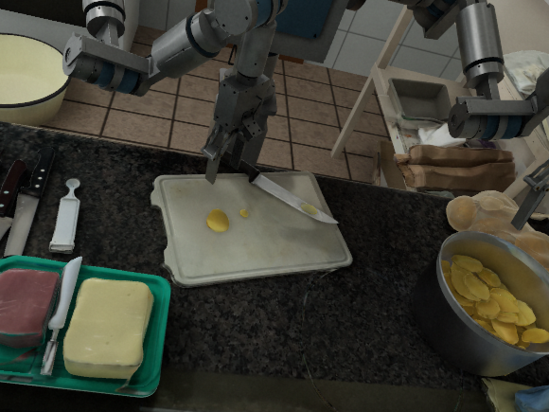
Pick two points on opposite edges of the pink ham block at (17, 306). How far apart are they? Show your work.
Real size ≈ 11.4 cm
Edge pixels: (8, 346), (26, 269)
Size in pixels = √((26 − 8)² + (346 − 269)²) = 79 px
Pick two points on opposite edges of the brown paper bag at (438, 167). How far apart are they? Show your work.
Real size ≈ 47.2 cm
Edge pixels: (396, 165), (514, 172)
Size in pixels = √((514 − 396)² + (172 − 165)²) = 118 px
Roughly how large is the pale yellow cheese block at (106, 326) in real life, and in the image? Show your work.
Real size ≈ 14.5 cm
Edge pixels: (97, 377), (116, 280)
Size in pixels = √((116 − 97)² + (377 − 280)²) = 99 px
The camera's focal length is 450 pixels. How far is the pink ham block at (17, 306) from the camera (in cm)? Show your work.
Depth = focal length × real size ÷ size in pixels = 450 × 11.4 ÷ 79 = 64.9 cm
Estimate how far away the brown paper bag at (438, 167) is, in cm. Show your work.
Depth = focal length × real size ÷ size in pixels = 450 × 47.2 ÷ 118 = 180.0 cm
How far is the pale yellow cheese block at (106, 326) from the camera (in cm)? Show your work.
Depth = focal length × real size ÷ size in pixels = 450 × 14.5 ÷ 99 = 65.9 cm
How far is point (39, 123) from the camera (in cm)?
219.2
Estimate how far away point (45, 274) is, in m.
0.673
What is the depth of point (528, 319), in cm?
86.1
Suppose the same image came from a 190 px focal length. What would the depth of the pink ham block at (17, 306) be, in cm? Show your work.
Depth = focal length × real size ÷ size in pixels = 190 × 11.4 ÷ 79 = 27.4 cm
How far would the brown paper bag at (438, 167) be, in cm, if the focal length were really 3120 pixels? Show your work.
Depth = focal length × real size ÷ size in pixels = 3120 × 47.2 ÷ 118 = 1248.0 cm
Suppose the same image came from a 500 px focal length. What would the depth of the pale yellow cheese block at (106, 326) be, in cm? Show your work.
Depth = focal length × real size ÷ size in pixels = 500 × 14.5 ÷ 99 = 73.2 cm
